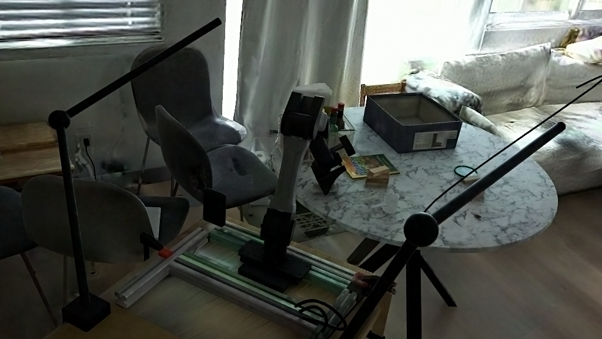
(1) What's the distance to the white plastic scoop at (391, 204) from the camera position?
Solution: 1.83 m or so.
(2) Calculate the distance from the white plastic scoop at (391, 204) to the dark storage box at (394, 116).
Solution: ~0.77 m
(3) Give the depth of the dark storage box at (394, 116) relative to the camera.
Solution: The camera is 2.51 m from the dark storage box at (394, 116).
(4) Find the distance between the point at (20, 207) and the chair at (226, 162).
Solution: About 0.86 m, straight-line.
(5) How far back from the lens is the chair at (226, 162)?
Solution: I'd estimate 2.64 m.
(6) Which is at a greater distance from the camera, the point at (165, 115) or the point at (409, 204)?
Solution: That's the point at (165, 115).
